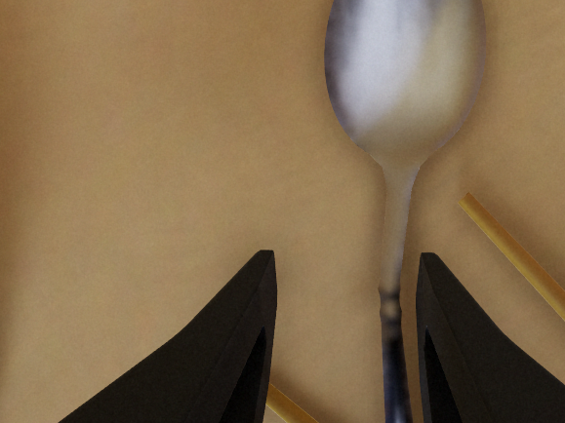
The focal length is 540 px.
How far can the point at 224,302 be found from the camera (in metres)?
0.089

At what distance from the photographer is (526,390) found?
0.062m

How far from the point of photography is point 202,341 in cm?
7.8

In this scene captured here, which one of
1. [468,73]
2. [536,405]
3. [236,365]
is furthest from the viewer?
[468,73]

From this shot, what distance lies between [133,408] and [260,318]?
0.115 ft

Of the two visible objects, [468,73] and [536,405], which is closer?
[536,405]

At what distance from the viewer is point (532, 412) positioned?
59 mm

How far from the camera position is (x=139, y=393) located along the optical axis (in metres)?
0.068

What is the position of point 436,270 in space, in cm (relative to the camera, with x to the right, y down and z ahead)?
(2.9, 1.1, 9.7)

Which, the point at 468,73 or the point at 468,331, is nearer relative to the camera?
the point at 468,331

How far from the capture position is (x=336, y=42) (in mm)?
125

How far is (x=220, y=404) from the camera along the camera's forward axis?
7.6cm

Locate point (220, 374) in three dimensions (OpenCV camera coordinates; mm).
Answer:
(-7, 21, 75)

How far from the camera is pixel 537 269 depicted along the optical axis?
4.59 inches

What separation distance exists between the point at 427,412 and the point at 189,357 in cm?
4.8
